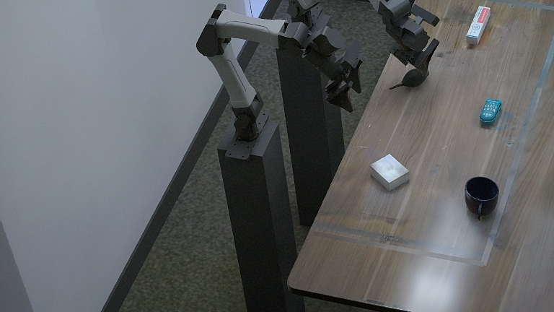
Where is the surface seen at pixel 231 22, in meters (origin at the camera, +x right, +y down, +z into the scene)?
(-0.123, -0.358, 4.107)

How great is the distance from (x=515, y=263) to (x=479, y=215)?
0.159 metres

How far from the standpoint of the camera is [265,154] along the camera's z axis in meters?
4.399

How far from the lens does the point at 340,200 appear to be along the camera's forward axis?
4212mm

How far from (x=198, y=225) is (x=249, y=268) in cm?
66.2

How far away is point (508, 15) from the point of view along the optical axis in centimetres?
469.1

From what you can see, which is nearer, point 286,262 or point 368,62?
point 286,262

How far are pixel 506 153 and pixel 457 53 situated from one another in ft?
1.470

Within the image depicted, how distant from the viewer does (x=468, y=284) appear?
395.0 cm

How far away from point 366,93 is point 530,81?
137.3cm

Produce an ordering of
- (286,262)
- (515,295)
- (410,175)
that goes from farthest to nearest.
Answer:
1. (286,262)
2. (410,175)
3. (515,295)

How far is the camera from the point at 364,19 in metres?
6.092

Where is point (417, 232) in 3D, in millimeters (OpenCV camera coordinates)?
(377, 206, 4097)

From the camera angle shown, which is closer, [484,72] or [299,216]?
[484,72]

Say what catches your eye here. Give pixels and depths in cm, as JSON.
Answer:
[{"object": "toothpaste box", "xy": [477, 32], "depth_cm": 460.5}, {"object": "dark blue mug", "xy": [480, 193], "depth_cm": 415.1}, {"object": "black air blower", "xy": [413, 79], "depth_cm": 446.7}, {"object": "teal floss container", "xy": [493, 107], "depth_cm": 436.3}, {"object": "white box", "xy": [393, 177], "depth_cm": 420.8}]

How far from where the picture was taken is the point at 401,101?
4.469 metres

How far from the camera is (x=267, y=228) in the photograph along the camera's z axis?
4593mm

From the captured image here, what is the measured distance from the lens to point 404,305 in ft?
12.878
